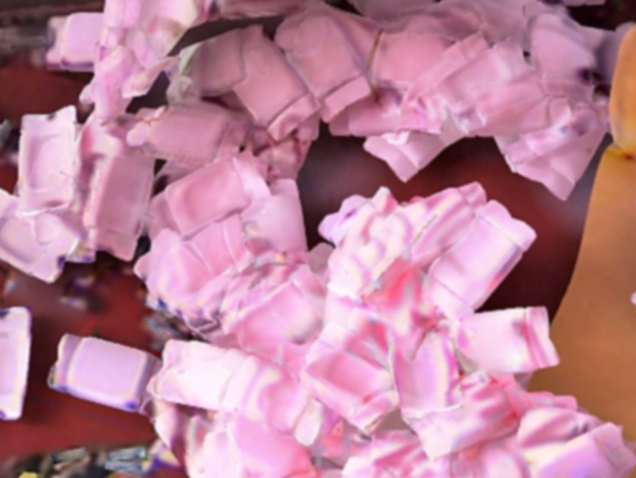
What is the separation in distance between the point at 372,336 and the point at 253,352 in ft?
0.086

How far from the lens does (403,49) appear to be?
76.2 cm

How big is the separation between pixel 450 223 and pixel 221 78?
0.066 metres

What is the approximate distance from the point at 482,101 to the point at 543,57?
1.9 cm

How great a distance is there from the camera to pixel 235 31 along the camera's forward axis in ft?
2.510

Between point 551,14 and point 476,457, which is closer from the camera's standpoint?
point 476,457

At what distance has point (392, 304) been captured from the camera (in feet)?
2.392

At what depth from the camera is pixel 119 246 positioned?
75.4 cm

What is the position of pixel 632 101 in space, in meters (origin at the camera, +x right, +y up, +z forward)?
(0.067, 0.029, 0.754)

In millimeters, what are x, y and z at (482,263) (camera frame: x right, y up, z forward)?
(34, -5, 726)

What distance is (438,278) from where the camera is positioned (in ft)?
2.388

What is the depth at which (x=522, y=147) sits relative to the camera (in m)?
0.757

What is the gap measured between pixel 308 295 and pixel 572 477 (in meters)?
0.069

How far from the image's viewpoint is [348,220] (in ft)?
2.450

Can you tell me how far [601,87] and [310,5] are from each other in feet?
0.215

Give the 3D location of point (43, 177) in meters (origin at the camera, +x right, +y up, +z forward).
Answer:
(-0.059, 0.013, 0.757)

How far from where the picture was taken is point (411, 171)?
2.498 feet

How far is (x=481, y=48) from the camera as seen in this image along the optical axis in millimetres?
758

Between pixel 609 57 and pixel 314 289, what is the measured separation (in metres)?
0.085
